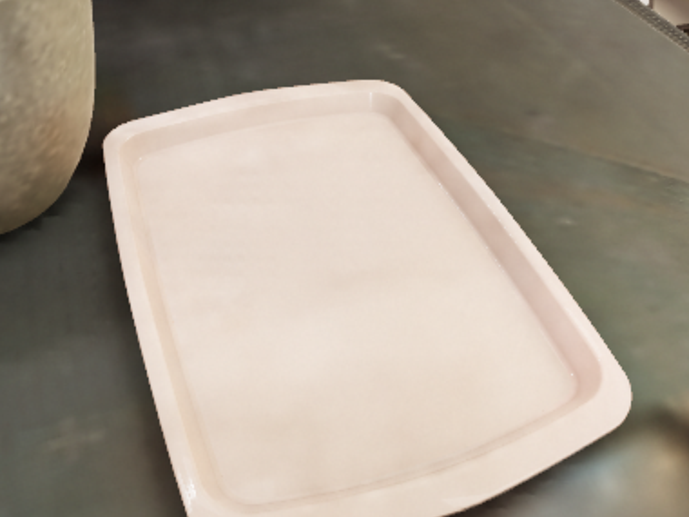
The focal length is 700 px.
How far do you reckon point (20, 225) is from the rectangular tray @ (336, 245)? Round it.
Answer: 13 centimetres.
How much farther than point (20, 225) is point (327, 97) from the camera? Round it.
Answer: 6 centimetres.
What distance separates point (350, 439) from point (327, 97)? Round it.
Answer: 18 centimetres.
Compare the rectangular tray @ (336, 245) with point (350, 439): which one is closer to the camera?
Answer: Point (350, 439).
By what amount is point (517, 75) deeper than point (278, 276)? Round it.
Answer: 12 centimetres.
